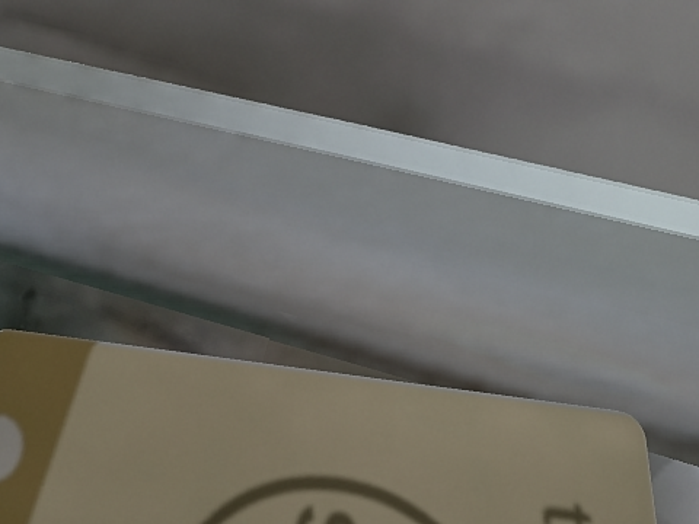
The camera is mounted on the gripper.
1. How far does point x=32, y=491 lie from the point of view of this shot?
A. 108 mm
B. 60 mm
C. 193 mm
A. 108 mm
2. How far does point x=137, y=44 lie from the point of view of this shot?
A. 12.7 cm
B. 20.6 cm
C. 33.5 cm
B. 20.6 cm
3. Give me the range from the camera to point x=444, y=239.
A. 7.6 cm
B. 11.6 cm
A. 7.6 cm
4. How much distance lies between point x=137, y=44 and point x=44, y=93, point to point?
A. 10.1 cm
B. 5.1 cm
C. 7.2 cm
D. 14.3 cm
D. 14.3 cm
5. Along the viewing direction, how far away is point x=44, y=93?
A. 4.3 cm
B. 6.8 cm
B. 6.8 cm
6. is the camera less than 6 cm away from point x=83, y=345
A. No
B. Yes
A. No
